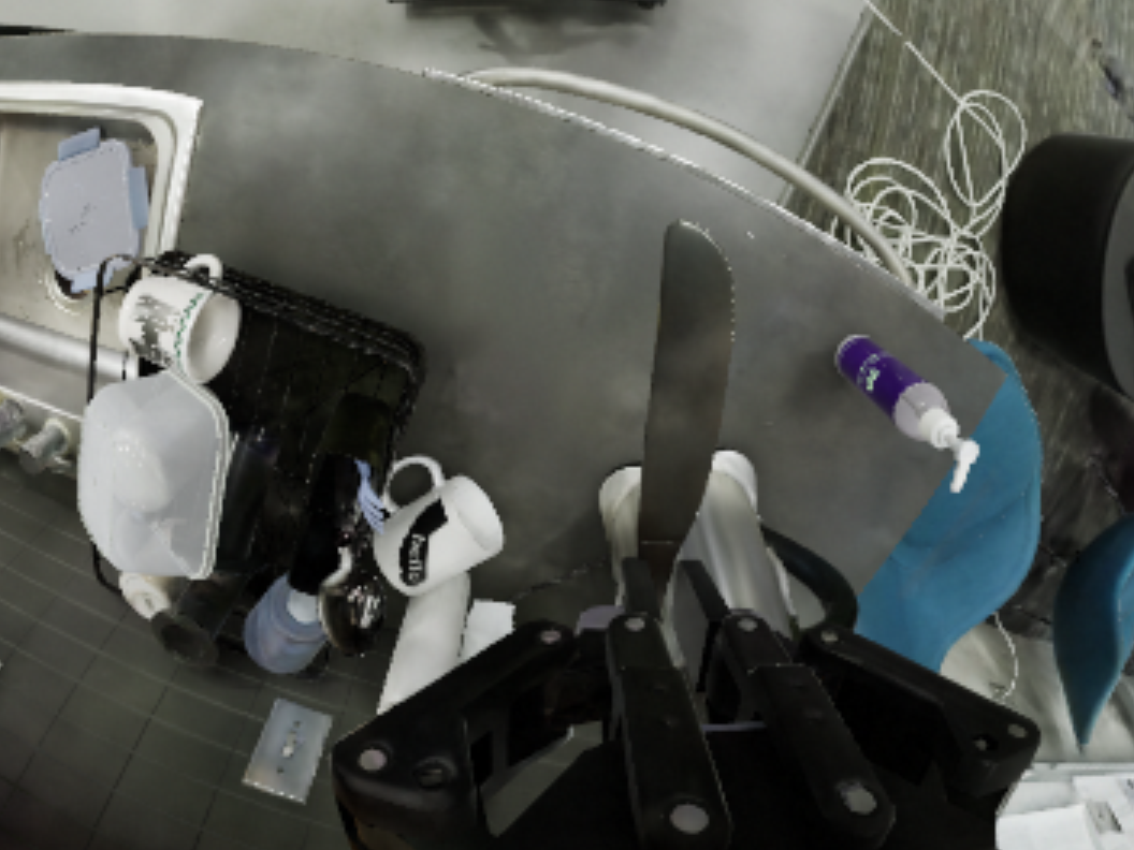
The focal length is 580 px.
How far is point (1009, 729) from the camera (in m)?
0.079
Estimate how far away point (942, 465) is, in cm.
58.3
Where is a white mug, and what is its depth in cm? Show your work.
Location: (413, 555)
Edge pixels: (374, 544), (483, 490)
Span in the image = √((483 - 374)² + (544 - 490)²) = 122 px
Physical span ≈ 12.6 cm
Depth = focal length · physical span / span in the image = 580 · 12.6 / 122 = 59.9 cm
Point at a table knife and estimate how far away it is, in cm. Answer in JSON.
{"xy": [684, 471], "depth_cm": 14.1}
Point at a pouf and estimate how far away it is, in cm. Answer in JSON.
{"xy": [1077, 220], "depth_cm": 85.9}
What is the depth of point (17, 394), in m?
0.526
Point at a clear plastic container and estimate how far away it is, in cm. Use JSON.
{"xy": [162, 500], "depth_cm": 38.7}
